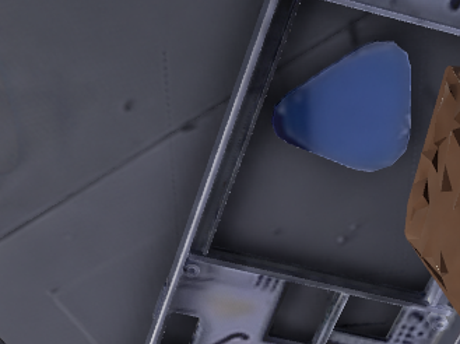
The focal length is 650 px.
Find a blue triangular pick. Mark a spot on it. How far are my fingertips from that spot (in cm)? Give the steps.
Where the fingertips would meet: at (107, 138), depth ≈ 8.7 cm
Blue triangular pick: at (318, 120), depth ≈ 13.9 cm
Forward = object depth - fingertip depth = 13.9 - 8.7 = 5.2 cm
Right of the fingertips ≈ 4.3 cm
Down from the fingertips ≈ -0.2 cm
Distance = √(forward² + right² + down²) = √(5.2² + 4.3² + (-0.2)²) = 6.8 cm
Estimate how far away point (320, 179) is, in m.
0.149
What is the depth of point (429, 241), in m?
0.084
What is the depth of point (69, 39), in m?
0.135
